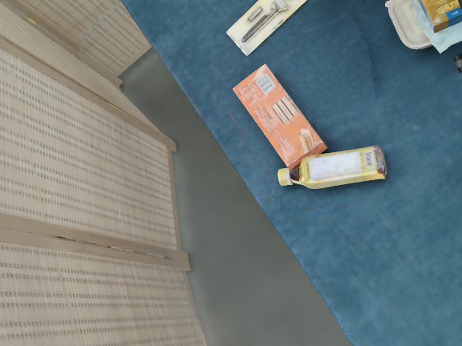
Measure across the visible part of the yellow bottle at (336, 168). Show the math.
Actual span ≈ 6.5 cm
Opposite edges: (334, 152), (339, 184)
Span in pixels = √((339 − 334)² + (184 − 152)²) = 32 px
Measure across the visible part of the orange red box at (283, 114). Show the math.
Actual span ≈ 8.7 cm
Opposite edges: (262, 131), (296, 105)
Span in pixels = √((296 − 262)² + (131 − 105)²) = 43 px
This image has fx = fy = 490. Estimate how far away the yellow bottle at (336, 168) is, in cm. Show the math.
Distance = focal length × actual span / span in pixels = 490 × 6.5 / 32 = 99.5 cm
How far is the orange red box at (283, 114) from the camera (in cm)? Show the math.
Distance = focal length × actual span / span in pixels = 490 × 8.7 / 43 = 99.1 cm
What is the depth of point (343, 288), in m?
0.93
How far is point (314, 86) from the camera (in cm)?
105.6
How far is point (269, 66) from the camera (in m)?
1.11
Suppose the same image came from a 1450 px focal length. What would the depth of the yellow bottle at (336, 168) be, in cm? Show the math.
Distance = focal length × actual span / span in pixels = 1450 × 6.5 / 32 = 294.5 cm
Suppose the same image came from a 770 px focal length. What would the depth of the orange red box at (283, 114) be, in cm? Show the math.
Distance = focal length × actual span / span in pixels = 770 × 8.7 / 43 = 155.8 cm
